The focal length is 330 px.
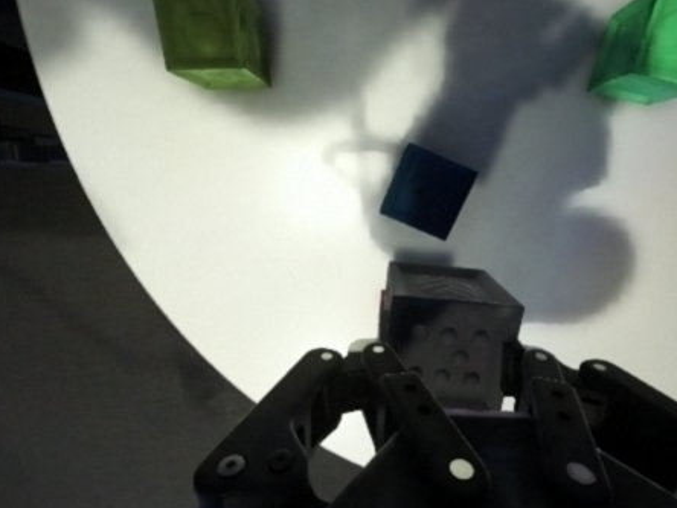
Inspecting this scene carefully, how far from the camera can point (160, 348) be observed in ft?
4.16

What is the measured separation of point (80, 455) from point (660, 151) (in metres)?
1.95

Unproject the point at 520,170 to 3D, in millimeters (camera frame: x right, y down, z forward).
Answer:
(160, -72, 271)

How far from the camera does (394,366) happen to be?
0.11m

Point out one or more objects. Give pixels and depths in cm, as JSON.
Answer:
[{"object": "dark blue block", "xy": [436, 203], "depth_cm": 24.0}, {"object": "green block", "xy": [638, 63], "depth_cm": 19.7}]

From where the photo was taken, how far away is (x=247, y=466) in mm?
74

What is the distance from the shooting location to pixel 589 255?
277mm

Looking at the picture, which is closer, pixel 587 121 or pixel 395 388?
pixel 395 388

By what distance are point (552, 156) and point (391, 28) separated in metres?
0.17

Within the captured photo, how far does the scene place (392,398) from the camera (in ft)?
0.29

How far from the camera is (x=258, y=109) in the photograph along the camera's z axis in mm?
296

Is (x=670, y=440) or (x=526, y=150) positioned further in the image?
(x=526, y=150)

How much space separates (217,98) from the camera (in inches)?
11.81

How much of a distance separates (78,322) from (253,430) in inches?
58.72

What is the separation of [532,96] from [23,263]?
5.101 ft

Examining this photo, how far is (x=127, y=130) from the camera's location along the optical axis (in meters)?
0.32

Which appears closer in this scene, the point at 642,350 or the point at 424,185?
the point at 424,185

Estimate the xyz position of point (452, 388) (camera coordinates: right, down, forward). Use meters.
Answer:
(0.052, 0.060, 0.139)
